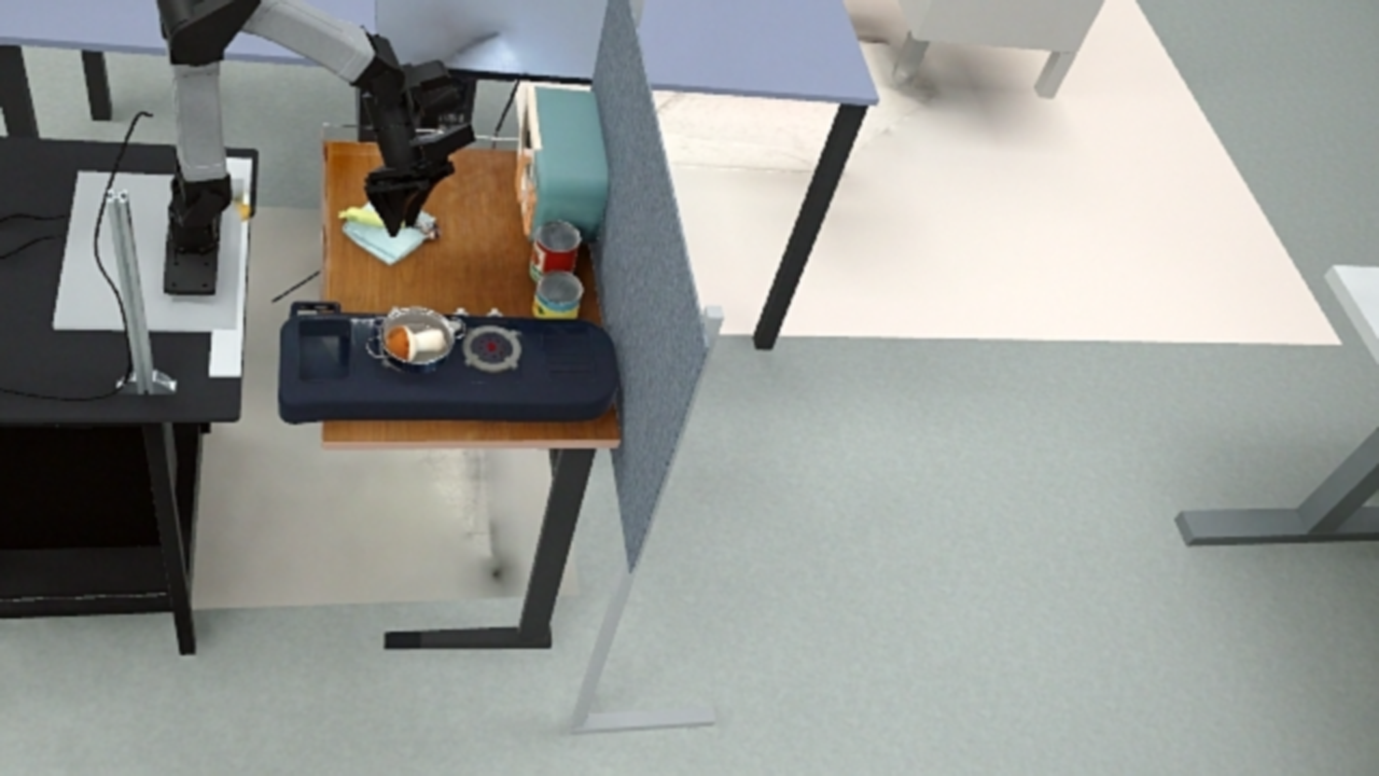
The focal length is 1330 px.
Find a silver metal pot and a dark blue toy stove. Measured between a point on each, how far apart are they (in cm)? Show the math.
Silver metal pot: pixel (425, 358), depth ≈ 181.3 cm
Dark blue toy stove: pixel (503, 356), depth ≈ 185.1 cm
Offset across the image ≈ 10.1 cm
Depth offset = 185.1 - 181.3 = 3.8 cm
Straight-line distance = √(offset across the image² + depth offset²) = √(10.1² + 3.8²) = 10.8 cm
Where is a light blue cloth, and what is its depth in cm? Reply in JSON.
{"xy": [365, 233], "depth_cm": 198.7}
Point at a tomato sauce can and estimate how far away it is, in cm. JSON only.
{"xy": [548, 259], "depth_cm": 196.4}
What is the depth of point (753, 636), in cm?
249.6
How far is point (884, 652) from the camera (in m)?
2.536
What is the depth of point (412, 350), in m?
1.777
